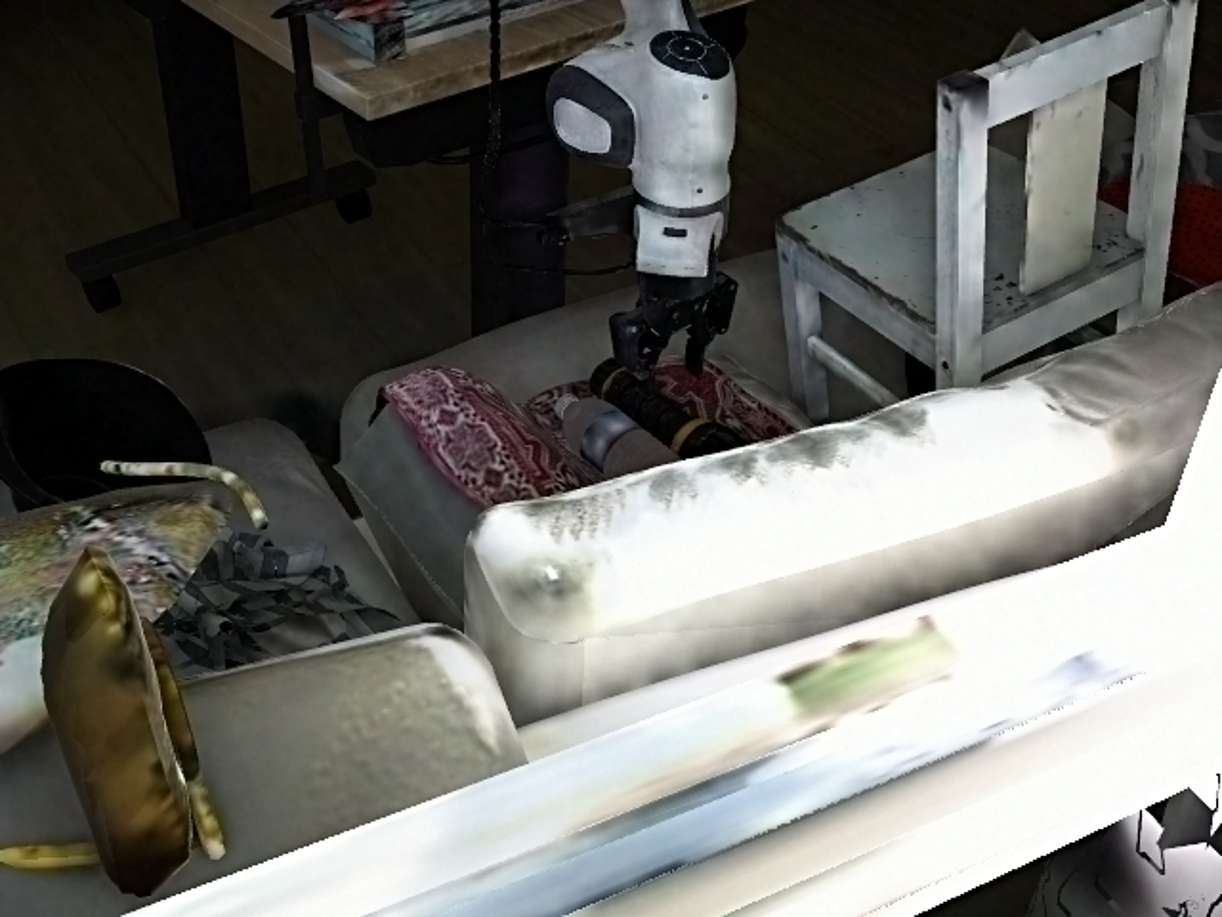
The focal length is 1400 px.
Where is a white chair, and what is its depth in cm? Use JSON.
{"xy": [1037, 264], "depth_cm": 129.5}
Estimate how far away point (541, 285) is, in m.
1.92
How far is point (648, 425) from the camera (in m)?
1.42
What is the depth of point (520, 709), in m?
0.90
